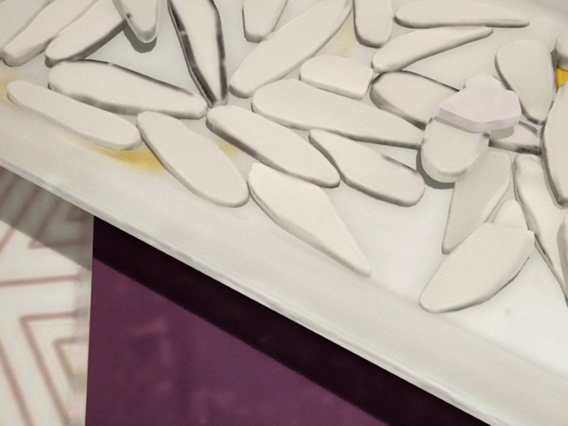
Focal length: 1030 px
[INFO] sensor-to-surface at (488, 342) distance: 0.240 m
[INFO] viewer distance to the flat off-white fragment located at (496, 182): 0.265 m
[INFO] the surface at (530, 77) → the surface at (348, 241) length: 0.073 m
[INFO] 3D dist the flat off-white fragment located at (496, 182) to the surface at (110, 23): 0.126 m
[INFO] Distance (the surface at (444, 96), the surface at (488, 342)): 0.075 m
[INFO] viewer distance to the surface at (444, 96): 0.283 m
